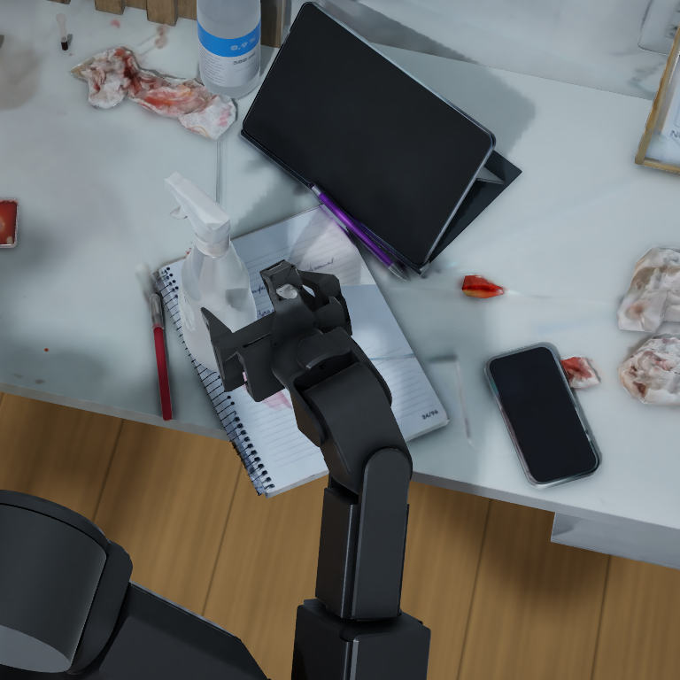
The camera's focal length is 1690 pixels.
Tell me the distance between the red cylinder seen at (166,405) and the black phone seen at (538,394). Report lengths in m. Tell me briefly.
I get 0.38 meters.
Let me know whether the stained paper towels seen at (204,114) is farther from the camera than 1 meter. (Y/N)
Y
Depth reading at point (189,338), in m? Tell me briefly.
The depth is 1.71 meters.
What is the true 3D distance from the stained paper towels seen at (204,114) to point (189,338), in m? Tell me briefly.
It's about 0.30 meters.
